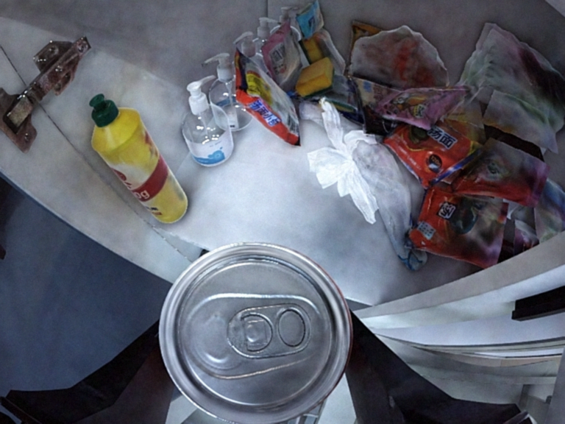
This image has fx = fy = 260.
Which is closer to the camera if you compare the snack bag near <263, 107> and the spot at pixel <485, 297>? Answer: spot at pixel <485, 297>
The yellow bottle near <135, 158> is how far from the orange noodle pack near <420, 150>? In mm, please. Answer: 390
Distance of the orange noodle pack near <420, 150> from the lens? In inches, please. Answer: 13.8
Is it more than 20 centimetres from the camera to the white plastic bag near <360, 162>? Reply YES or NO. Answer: YES
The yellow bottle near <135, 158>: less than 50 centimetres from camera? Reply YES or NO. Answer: YES
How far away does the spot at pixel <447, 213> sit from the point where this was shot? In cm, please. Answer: 34.3
